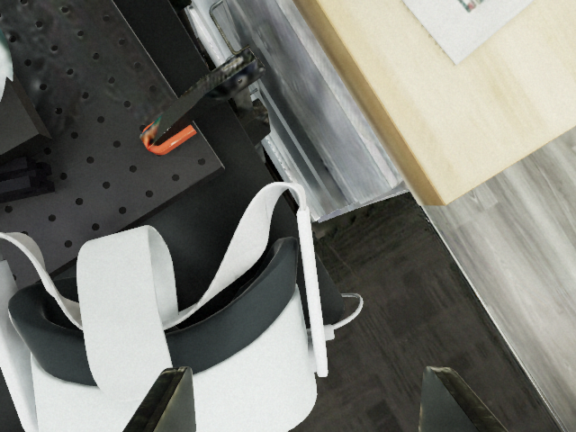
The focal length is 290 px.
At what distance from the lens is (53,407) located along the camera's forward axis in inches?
6.08

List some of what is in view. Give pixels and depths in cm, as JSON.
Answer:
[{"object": "clamp", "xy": [207, 86], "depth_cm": 21.3}, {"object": "headset", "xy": [47, 357], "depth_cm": 15.4}, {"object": "drawer", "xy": [306, 84], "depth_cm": 34.9}]

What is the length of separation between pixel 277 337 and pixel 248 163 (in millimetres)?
149

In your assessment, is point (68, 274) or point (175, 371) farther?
point (68, 274)

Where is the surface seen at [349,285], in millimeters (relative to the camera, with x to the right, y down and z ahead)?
(231, 261, 1076)

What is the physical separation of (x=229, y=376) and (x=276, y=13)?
1.145 ft

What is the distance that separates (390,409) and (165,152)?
3.954 ft

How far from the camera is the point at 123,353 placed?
120mm

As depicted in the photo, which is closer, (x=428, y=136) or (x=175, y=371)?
(x=175, y=371)

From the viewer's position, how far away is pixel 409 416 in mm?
1045

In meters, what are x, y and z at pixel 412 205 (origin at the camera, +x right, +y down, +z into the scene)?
(0.479, -0.040, 1.104)

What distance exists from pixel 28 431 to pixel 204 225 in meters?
0.165

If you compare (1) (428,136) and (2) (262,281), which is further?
(1) (428,136)

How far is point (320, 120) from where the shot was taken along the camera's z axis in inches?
14.64

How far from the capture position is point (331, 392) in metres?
1.045

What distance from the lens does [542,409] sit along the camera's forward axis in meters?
1.058

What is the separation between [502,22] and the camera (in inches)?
9.53

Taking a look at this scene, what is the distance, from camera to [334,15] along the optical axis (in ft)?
0.792
